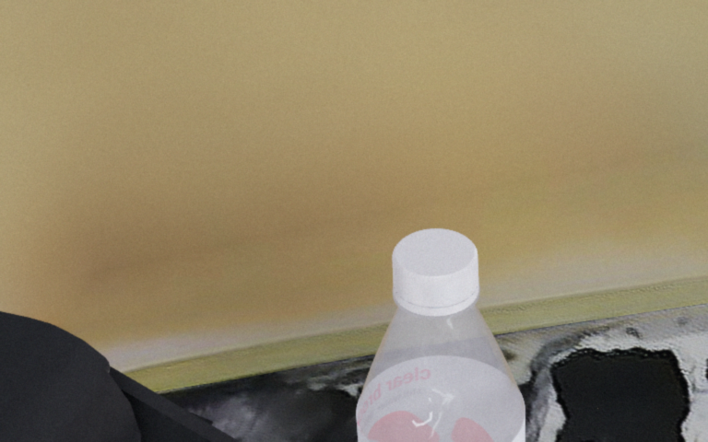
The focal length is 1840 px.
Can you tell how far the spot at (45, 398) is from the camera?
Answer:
About 15.8 in
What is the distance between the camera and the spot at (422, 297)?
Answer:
About 25.8 in
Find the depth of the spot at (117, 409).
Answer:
About 16.4 in
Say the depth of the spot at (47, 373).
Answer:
About 16.1 in
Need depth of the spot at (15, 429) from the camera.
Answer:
About 15.4 in
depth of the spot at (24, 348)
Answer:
About 16.2 in
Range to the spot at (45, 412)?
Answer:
About 15.7 in
